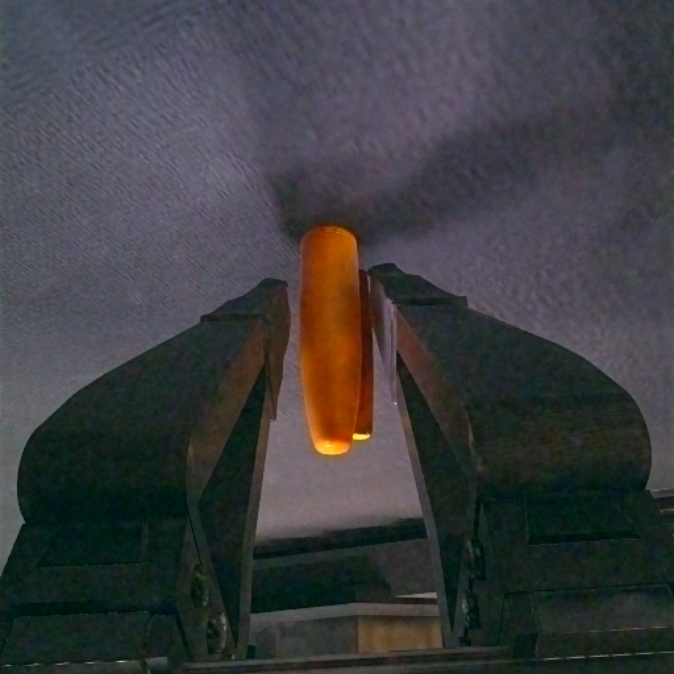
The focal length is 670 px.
Q1. Depth estimate for the surface at [99, 191], please.
A1. Approx. 5.5 in

Q2. Depth estimate for the pen cap at [321, 302], please.
A2. Approx. 5.6 in

Q3. Depth estimate for the surface at [291, 157], please.
A3. Approx. 5.3 in

Q4. Depth estimate for the surface at [123, 275], please.
A4. Approx. 6.6 in

